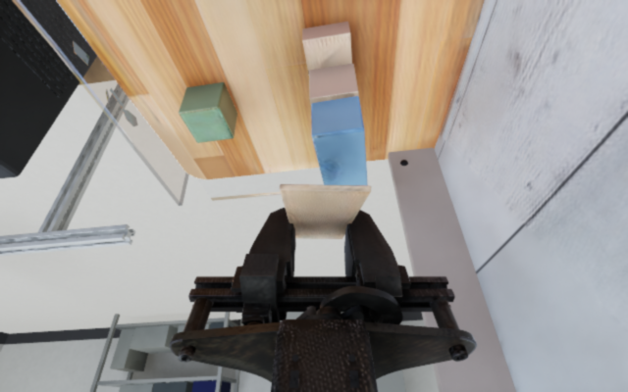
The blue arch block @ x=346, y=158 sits 0.186 metres from the camera.
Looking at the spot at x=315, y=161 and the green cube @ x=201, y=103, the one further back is the spot at x=315, y=161.
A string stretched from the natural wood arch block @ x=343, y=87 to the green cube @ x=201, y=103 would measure 0.099 metres.
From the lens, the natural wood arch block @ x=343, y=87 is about 0.187 metres away.
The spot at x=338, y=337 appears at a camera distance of 0.095 metres.
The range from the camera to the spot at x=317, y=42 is 0.188 metres.
